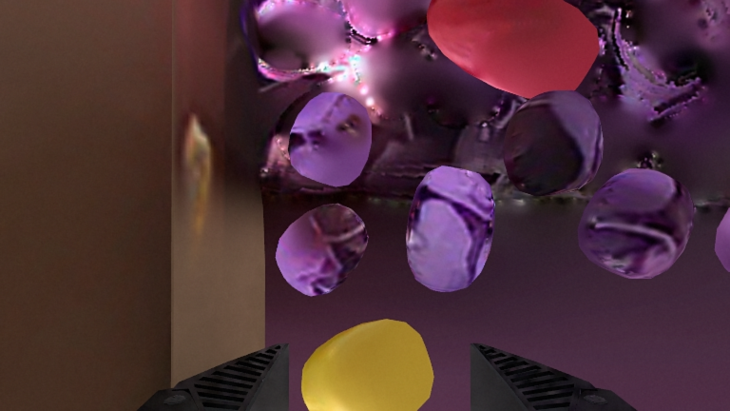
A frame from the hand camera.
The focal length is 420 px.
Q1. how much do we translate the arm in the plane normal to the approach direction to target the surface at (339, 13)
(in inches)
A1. left by 0.7in / up by 6.3in

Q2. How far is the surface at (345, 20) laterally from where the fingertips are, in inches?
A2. left by 0.6in

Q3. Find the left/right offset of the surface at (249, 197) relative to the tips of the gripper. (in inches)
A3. left by 2.2in

